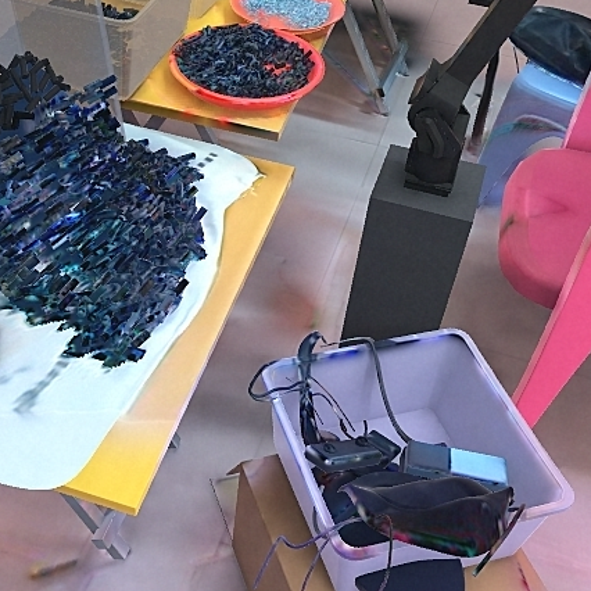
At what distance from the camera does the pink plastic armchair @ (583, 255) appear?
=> About 1.309 meters.
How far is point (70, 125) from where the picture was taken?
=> About 1.124 meters.
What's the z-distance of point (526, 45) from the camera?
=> About 1.952 meters.
